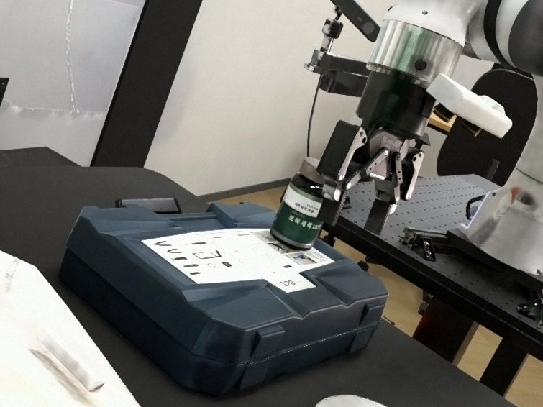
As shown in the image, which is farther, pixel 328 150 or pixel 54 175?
pixel 54 175

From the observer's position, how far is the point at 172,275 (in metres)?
0.827

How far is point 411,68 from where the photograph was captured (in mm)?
775

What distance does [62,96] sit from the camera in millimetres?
2459

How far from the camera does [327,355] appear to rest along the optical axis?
38.29 inches

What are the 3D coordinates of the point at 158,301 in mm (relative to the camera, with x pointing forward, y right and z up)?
(814, -118, -103)

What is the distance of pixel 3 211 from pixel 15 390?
0.679 m

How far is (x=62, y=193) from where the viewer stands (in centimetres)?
116.6

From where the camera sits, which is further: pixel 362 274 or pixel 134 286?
pixel 362 274

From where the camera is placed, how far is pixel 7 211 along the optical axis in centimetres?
103.4

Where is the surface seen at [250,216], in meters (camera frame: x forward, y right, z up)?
(1.111, -0.030, -0.018)

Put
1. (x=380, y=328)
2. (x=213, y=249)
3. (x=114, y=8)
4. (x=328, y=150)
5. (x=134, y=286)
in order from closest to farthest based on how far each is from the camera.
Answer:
(x=328, y=150) → (x=134, y=286) → (x=213, y=249) → (x=380, y=328) → (x=114, y=8)

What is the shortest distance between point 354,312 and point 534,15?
16.18 inches

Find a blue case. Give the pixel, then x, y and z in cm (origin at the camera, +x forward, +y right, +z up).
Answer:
(206,323), at (78.1, -6.6, -12.0)

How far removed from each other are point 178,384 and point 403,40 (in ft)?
1.367

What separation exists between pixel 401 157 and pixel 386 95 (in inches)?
3.31

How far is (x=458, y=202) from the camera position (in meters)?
1.788

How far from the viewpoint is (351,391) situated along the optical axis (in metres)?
0.944
